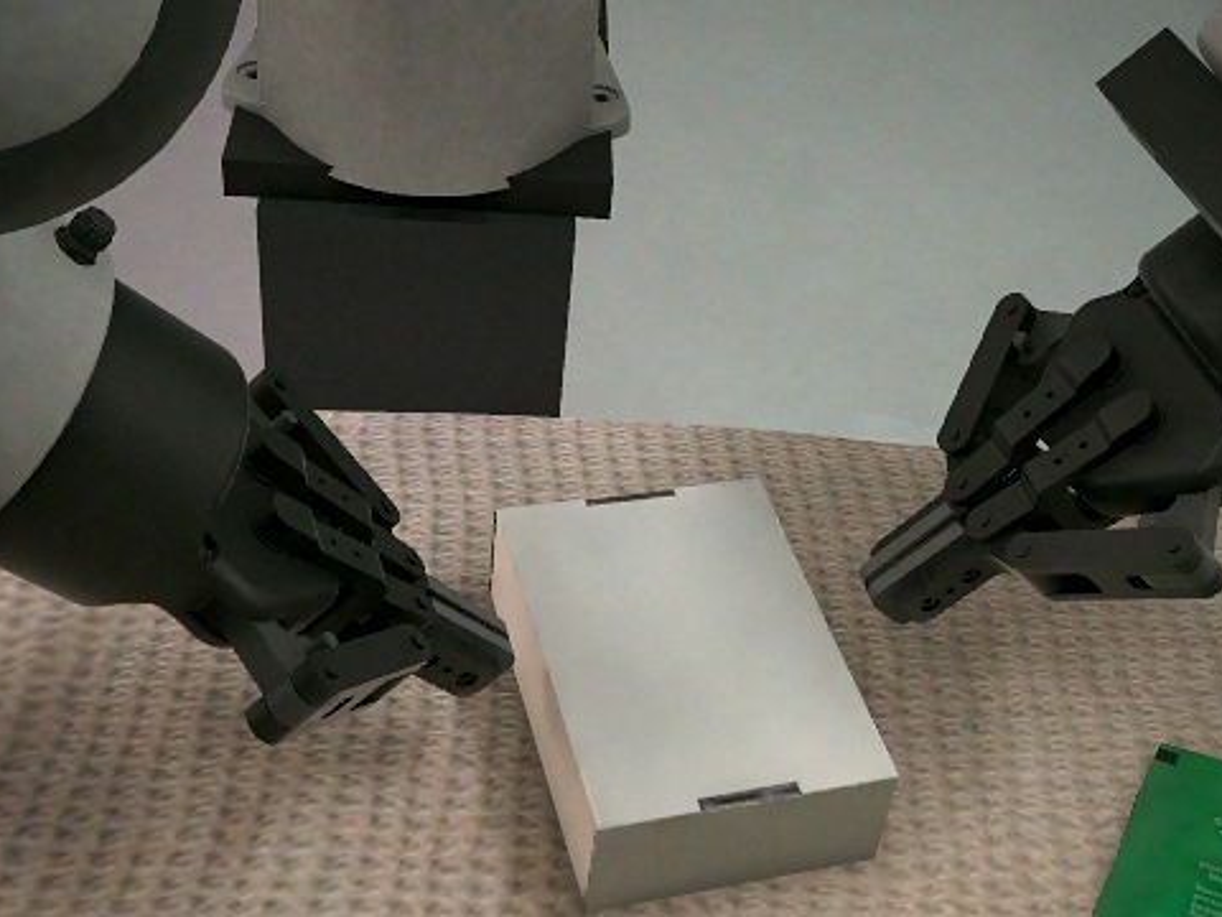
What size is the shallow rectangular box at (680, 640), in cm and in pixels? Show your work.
Actual size ~ 13.5 cm
Edge pixels: (637, 494), (753, 880)
Size in the image = sqrt((753 - 637)**2 + (880 - 494)**2) = 403 px
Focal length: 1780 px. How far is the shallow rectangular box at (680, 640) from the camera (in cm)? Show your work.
Depth = focal length * actual size / size in the image = 1780 * 13.5 / 403 = 59.6 cm
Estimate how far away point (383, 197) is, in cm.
78.3
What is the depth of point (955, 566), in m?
0.55
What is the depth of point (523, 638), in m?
0.57
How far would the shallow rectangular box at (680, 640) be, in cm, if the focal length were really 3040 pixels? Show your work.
Depth = focal length * actual size / size in the image = 3040 * 13.5 / 403 = 101.8 cm
